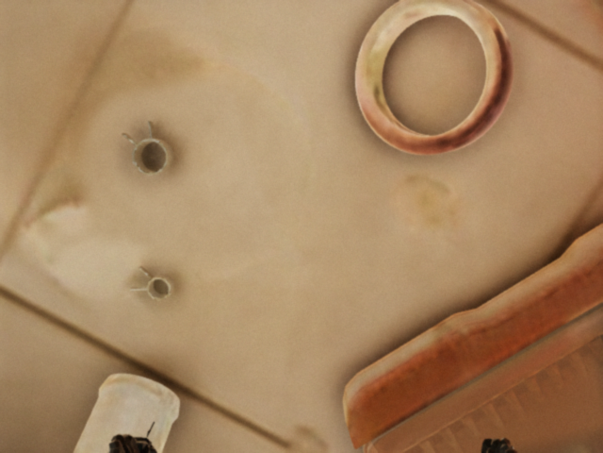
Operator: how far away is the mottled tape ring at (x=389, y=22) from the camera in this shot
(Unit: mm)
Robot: 212 mm
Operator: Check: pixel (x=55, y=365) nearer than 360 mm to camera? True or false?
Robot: true
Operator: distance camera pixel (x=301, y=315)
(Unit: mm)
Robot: 246 mm
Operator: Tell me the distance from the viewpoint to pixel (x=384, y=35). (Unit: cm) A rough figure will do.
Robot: 21 cm
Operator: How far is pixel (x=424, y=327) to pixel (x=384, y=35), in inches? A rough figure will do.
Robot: 5 in
